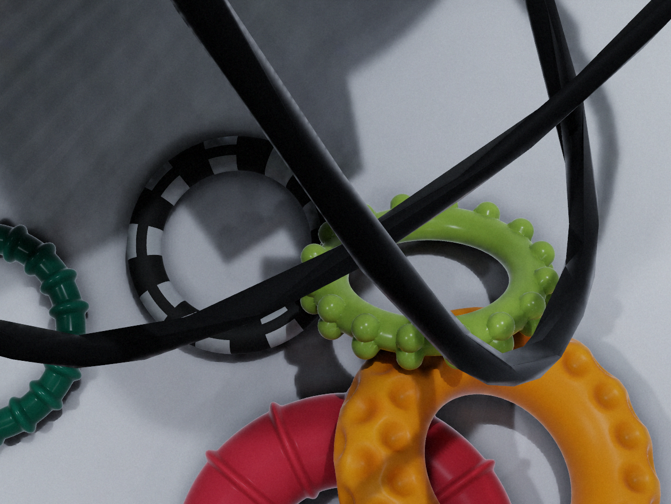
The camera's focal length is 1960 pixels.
(1) Distance between the spot at pixel (331, 262) and the dark green ring at (51, 285) please
Use millimetres.
Solution: 233 millimetres.
(2) Is the separation between the dark green ring at (51, 285) and the camera under 200 millimetres? Return a boolean.
Solution: False
(3) Camera-to-spot at pixel (81, 493) range? Use millimetres.
Solution: 538 millimetres.
(4) Give the depth of the spot at pixel (593, 2) relative to the camera. Use millimetres.
Solution: 549 millimetres.
